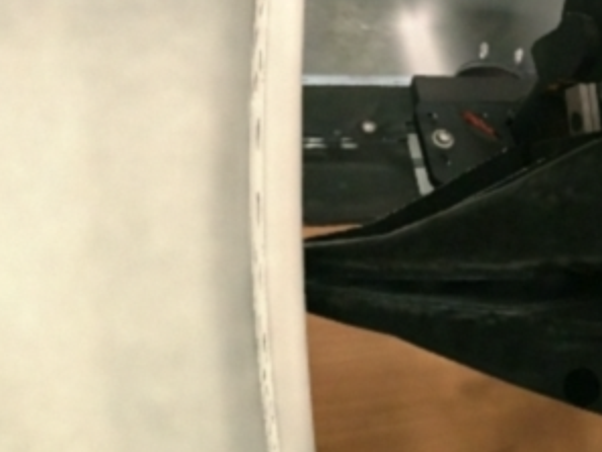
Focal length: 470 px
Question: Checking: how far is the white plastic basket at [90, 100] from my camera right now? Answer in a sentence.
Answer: From where the picture was taken, the white plastic basket at [90, 100] is about 155 mm away.

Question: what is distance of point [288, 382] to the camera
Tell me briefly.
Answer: The camera sees point [288, 382] at a depth of 89 mm.

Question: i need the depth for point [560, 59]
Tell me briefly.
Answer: Along the camera's viewing axis, point [560, 59] is 216 mm out.

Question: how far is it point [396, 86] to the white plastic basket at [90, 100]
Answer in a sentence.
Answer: Point [396, 86] and the white plastic basket at [90, 100] are 257 mm apart.

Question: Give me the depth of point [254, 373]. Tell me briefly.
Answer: The camera is separated from point [254, 373] by 169 mm.

